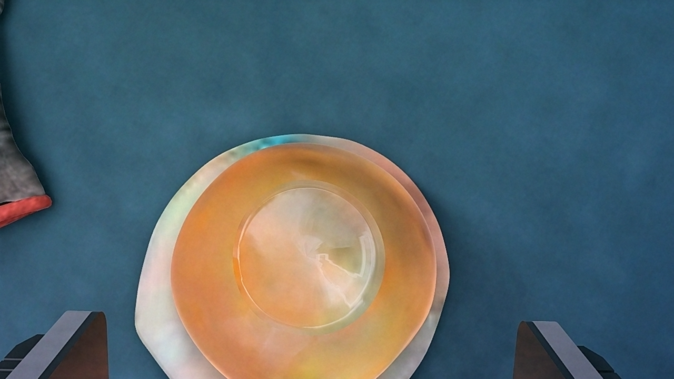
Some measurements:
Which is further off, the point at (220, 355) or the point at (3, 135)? point at (3, 135)
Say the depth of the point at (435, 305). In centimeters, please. 21.4
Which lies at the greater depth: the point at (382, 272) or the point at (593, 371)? point at (382, 272)
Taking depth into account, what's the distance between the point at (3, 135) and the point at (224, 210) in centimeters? 8.4
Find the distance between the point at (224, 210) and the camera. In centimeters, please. 16.9
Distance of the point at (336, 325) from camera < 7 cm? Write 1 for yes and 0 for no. 0
